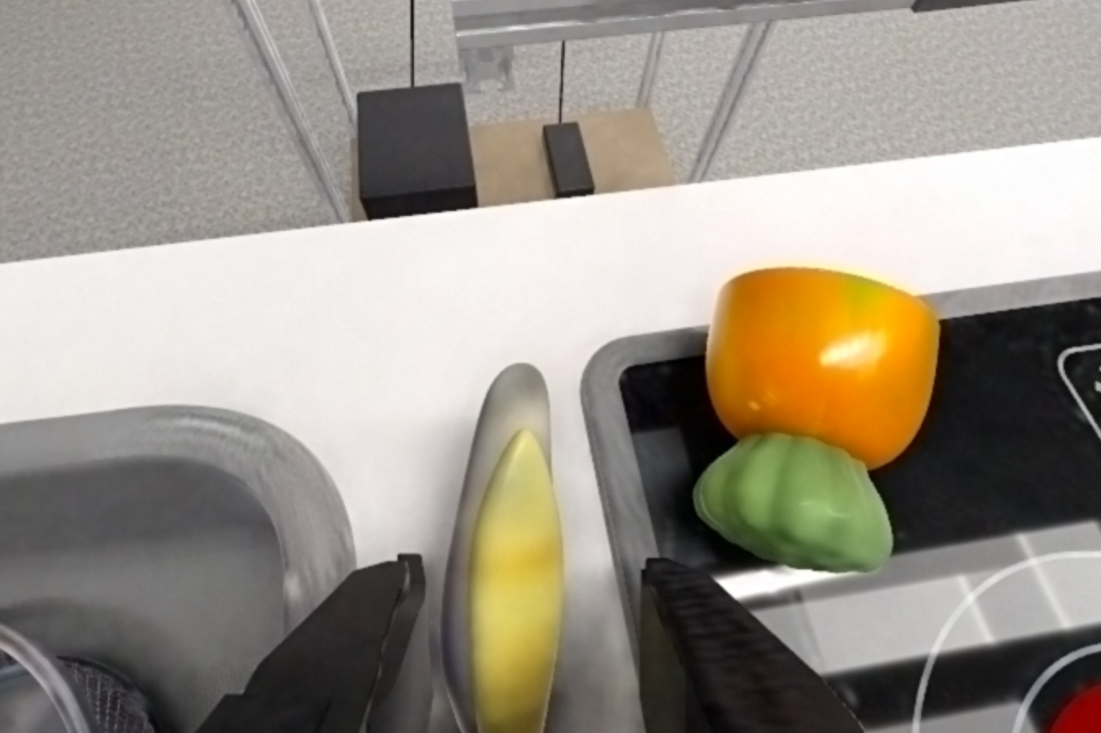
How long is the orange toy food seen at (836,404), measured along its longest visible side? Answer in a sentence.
That's around 4.8 cm.
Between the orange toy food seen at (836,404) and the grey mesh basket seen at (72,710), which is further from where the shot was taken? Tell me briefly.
Farther: the grey mesh basket
